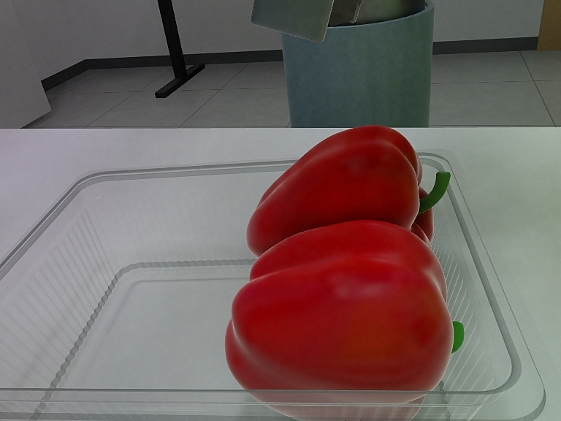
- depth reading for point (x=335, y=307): 14.6 cm.
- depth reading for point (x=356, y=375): 14.5 cm.
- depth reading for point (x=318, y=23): 16.4 cm.
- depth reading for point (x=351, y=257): 15.8 cm.
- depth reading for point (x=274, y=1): 16.4 cm.
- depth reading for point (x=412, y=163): 22.4 cm.
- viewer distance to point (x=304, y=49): 53.0 cm.
